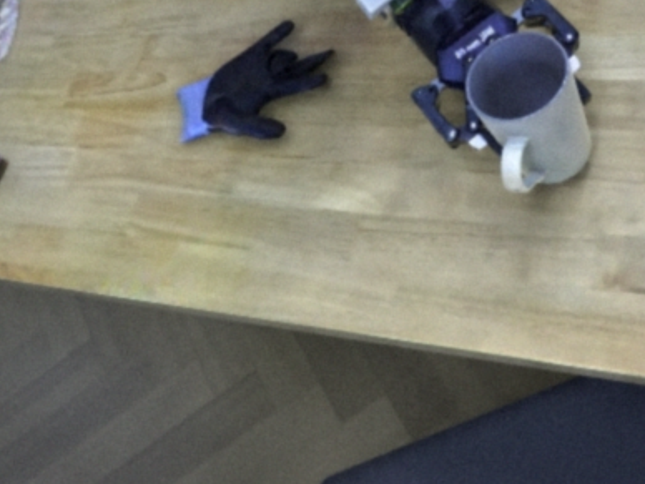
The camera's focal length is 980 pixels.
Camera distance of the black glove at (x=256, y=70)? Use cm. About 107.2cm
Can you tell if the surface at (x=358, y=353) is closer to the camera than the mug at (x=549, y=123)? No
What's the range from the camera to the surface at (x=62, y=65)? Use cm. About 123.9cm
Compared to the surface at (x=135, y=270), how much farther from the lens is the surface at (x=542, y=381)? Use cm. About 45.7cm
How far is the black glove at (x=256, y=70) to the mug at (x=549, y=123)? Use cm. About 39.4cm
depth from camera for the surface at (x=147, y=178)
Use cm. About 110.8cm
